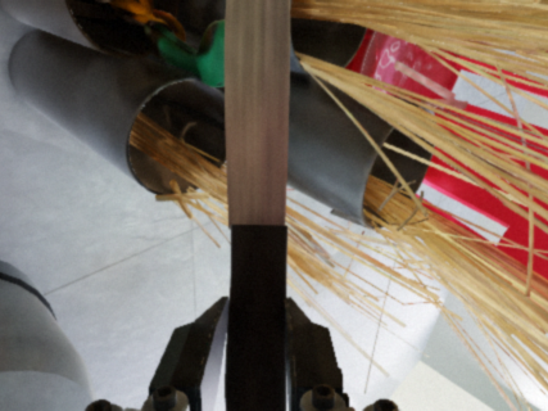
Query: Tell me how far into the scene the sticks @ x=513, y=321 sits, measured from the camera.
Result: Around 10.7 in.
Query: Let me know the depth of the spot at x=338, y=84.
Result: Around 11.6 in.
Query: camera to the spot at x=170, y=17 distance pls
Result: Around 13.5 in.
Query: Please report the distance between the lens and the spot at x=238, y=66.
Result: Around 6.2 in.
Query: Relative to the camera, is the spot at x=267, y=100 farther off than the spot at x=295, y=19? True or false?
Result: False.
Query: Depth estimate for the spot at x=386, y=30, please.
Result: Around 11.5 in.
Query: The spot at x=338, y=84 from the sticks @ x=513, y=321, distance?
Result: Around 8.2 in.
